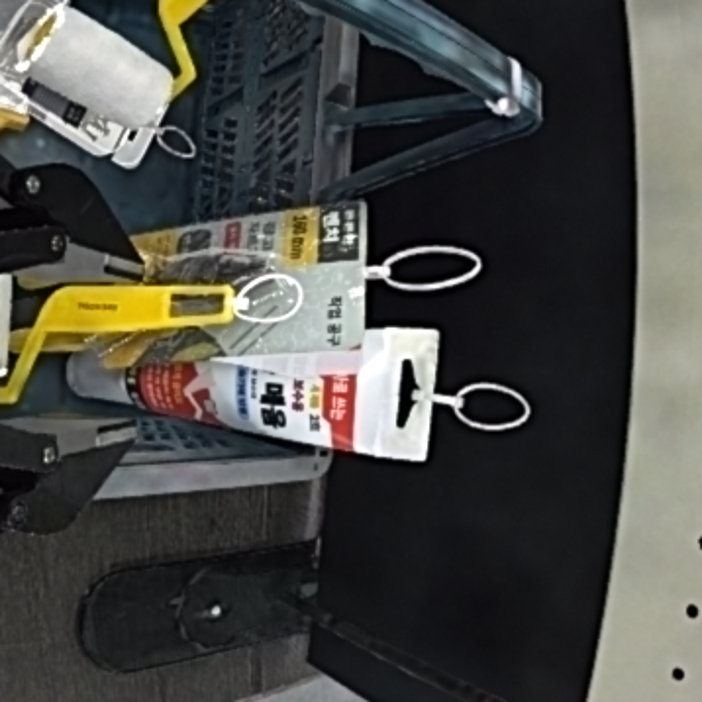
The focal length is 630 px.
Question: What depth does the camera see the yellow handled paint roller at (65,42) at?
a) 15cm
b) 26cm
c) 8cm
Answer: b)

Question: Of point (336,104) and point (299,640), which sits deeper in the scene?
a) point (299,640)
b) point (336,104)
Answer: a)

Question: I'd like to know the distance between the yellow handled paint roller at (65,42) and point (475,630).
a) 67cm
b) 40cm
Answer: b)

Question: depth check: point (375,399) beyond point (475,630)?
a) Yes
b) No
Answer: b)

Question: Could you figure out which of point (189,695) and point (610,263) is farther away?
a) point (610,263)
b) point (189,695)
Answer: b)

